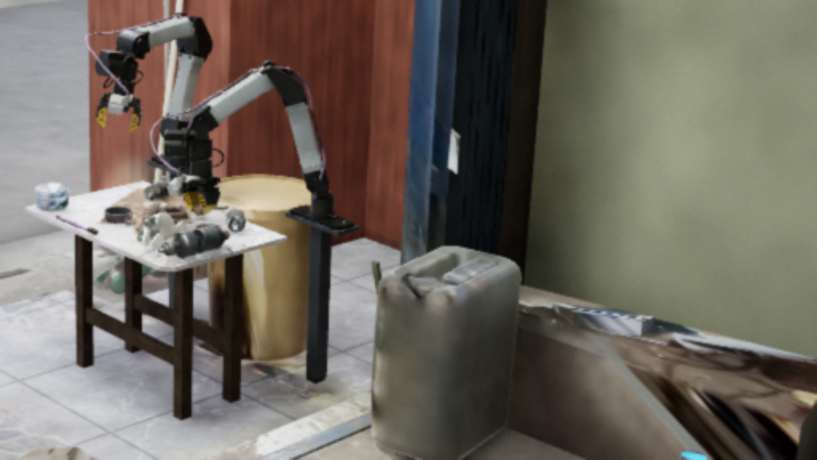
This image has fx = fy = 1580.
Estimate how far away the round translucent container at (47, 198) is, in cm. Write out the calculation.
Actual size ≈ 8.9 cm
Opposite edges: (35, 198), (68, 198)
Apparent size = 68 - 35 = 33 px
Depth = focal length × actual size / apparent size = 1580 × 8.9 / 33 = 426.1 cm
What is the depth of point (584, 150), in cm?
414.2
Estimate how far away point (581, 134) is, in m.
4.14
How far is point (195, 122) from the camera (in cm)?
414.5
